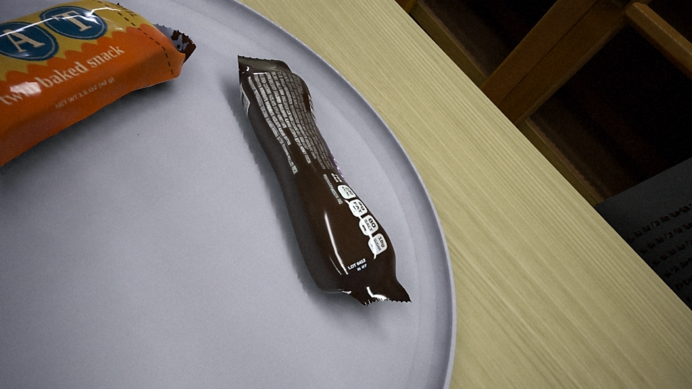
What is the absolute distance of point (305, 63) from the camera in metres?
0.250

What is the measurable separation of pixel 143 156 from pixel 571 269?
0.253 metres

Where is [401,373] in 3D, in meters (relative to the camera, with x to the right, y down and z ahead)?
(0.020, 0.066, 0.162)

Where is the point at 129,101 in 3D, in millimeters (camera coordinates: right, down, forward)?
(-88, -38, 180)

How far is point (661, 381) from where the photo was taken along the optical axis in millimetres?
253

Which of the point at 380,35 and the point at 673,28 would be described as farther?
the point at 673,28

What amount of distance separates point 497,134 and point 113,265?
0.962 ft

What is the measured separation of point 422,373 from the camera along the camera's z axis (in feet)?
0.532

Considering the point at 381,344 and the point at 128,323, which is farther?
the point at 381,344

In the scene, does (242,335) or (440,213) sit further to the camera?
(440,213)

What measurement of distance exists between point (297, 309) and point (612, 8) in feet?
3.077

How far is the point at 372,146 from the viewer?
0.238m

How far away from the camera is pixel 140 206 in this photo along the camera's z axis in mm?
153

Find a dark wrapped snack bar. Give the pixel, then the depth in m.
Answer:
(293,138), 0.184 m

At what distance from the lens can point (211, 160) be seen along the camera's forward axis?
182mm

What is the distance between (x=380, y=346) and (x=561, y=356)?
0.112 m

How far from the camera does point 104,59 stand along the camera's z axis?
154 mm

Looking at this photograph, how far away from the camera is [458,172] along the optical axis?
28.3 centimetres
